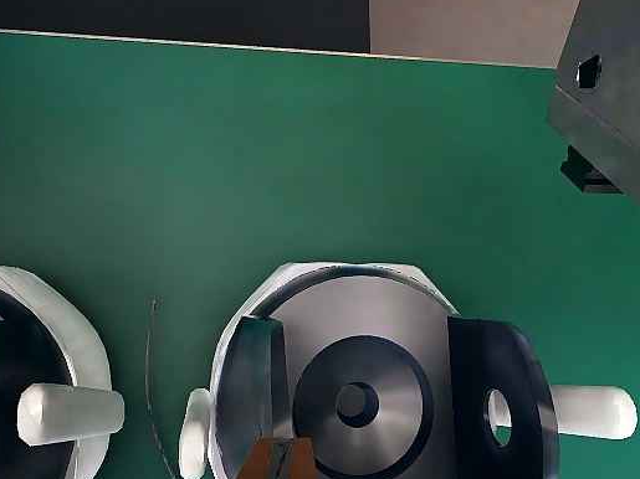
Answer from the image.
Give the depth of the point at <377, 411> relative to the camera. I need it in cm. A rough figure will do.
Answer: 24 cm
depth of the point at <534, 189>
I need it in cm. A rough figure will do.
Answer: 33 cm
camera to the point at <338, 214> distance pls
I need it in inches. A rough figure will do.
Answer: 12 in
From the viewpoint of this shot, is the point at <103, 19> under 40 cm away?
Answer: No
